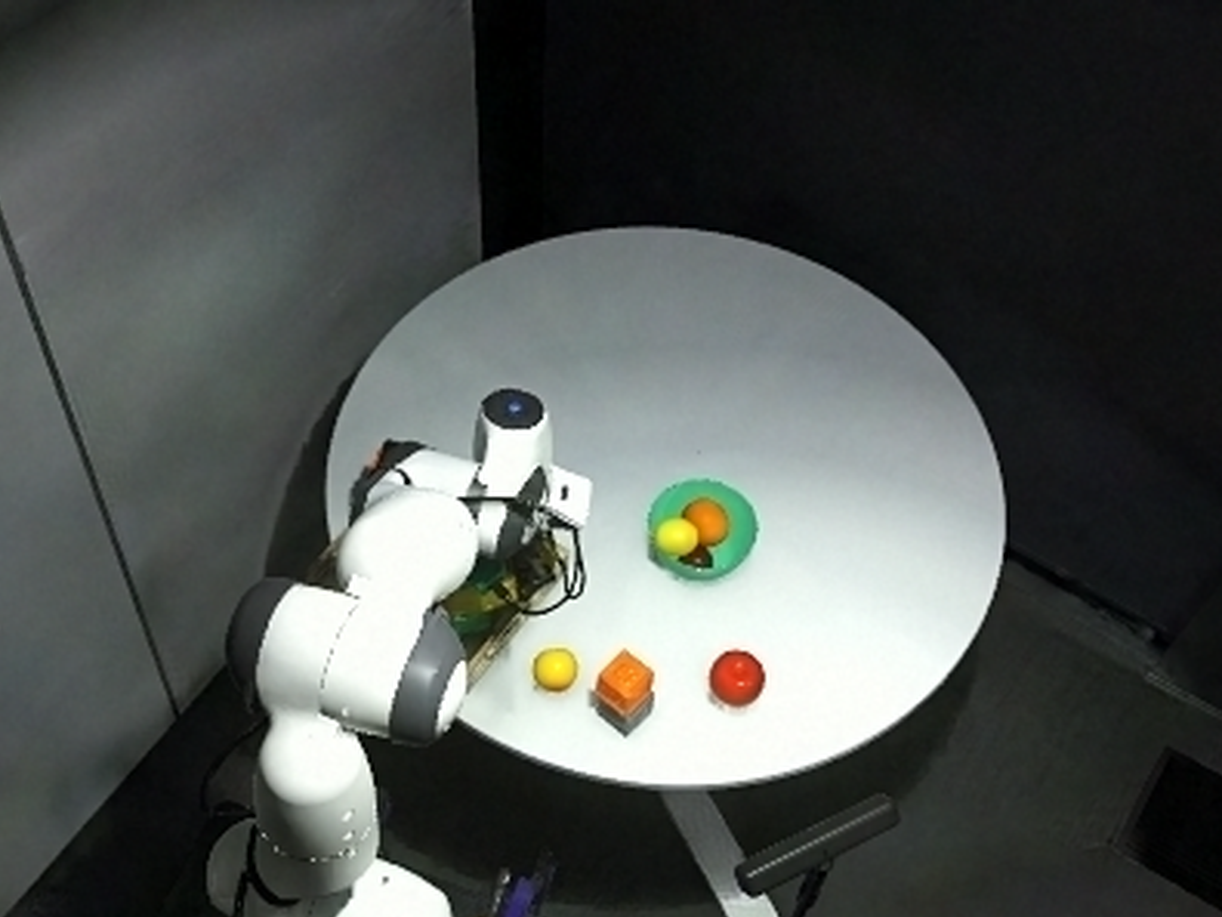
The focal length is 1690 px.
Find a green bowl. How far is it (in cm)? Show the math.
Pixel: (726, 495)
Endpoints: (665, 491), (738, 564)
Span in the image = √((738 - 665)² + (564 - 491)²) = 103 px
Physical span ≈ 14.8 cm
Distance = focal length × physical span / span in the image = 1690 × 14.8 / 103 = 242.8 cm
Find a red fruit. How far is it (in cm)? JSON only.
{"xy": [735, 680], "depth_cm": 224.2}
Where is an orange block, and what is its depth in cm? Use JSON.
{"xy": [621, 686], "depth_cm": 220.0}
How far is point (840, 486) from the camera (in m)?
2.505
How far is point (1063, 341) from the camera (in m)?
2.718
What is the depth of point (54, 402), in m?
2.305
